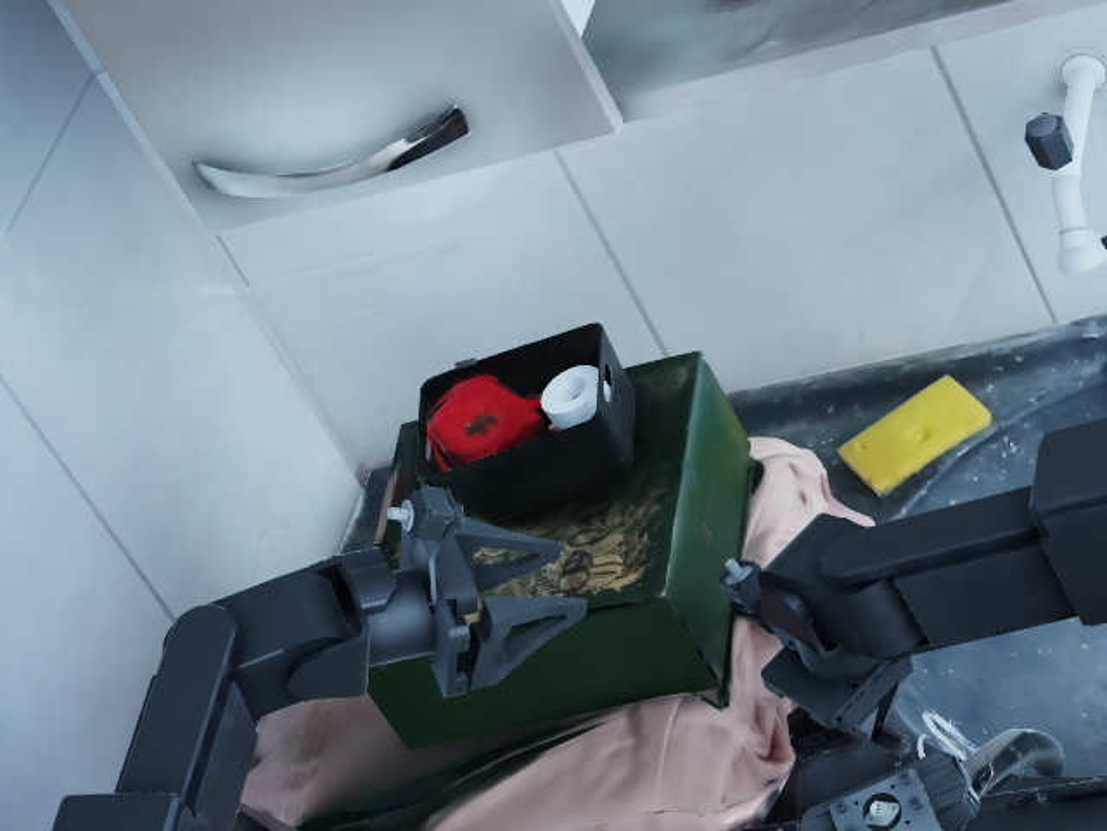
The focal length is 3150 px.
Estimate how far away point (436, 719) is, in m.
2.315
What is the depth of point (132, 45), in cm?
215.1
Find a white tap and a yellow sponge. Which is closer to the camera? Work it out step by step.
White tap: pixel (1057, 144), depth ≈ 223.6 cm
Yellow sponge: pixel (907, 445), depth ≈ 249.9 cm
Comparison: 223.6 < 249.9
Closer to the camera: white tap
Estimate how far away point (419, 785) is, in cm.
236.8
